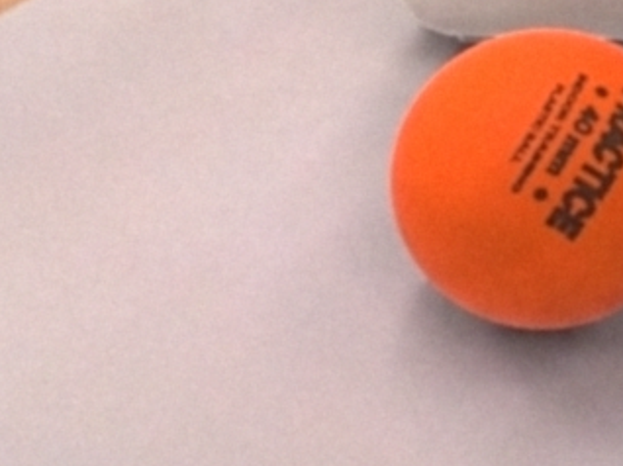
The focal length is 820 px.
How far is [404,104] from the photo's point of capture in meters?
0.172

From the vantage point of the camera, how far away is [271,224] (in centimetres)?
14.8

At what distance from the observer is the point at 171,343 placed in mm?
129

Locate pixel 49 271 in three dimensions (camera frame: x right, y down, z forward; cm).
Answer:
(-4.7, 0.7, 14.9)

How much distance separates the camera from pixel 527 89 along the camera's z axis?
96 mm

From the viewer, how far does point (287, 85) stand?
0.613 feet

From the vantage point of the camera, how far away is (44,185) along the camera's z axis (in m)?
0.172

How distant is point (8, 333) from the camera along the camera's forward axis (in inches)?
5.42

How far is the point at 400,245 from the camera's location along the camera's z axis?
138mm

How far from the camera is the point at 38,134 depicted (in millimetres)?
189
